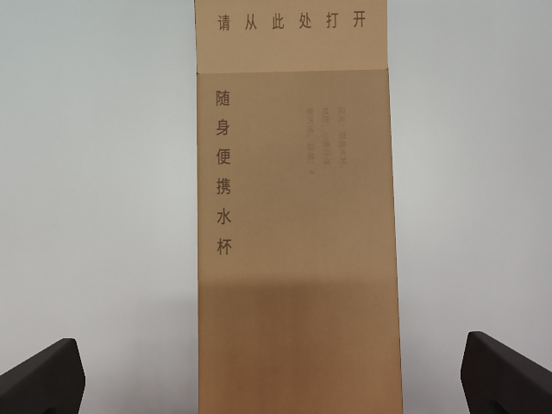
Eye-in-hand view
The fingertips would come level with the spot at (547,173) after a forward move of 115 millimeters.
In the gripper's forward direction, the gap from the tips to the spot at (491,65) measures 141 millimeters.
In the wrist camera view, aligning the jaws with the spot at (491,65) takes a move of 100 millimeters to the right and 40 millimeters up.
Measured left/right from the fingertips, the spot at (334,18) sits 20 millimeters to the right.
The gripper, to aim squarely at the spot at (334,18), must move in the image up.
